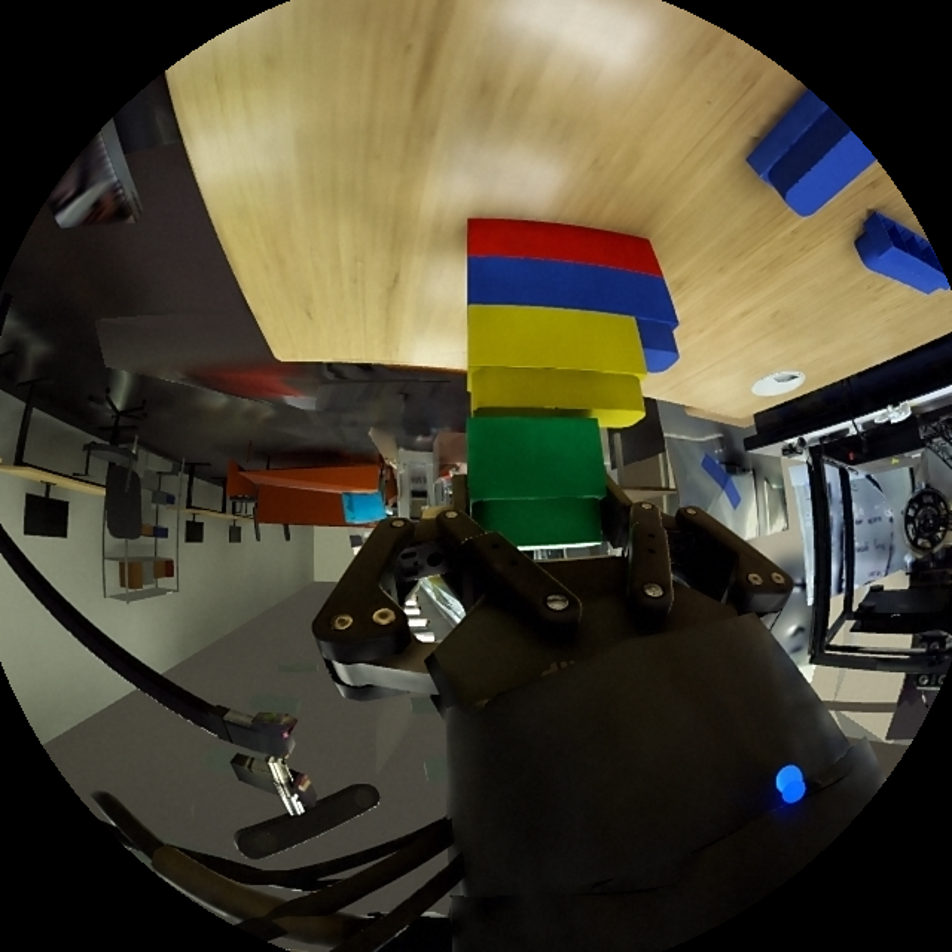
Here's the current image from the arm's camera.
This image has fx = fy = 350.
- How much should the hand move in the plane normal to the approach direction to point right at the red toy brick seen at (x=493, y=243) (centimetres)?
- left 1.5 cm, then up 13.3 cm
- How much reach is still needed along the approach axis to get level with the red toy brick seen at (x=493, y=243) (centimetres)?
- ~5.8 cm
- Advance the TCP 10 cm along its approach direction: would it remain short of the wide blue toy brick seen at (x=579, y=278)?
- no
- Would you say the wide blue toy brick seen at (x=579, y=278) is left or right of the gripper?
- right
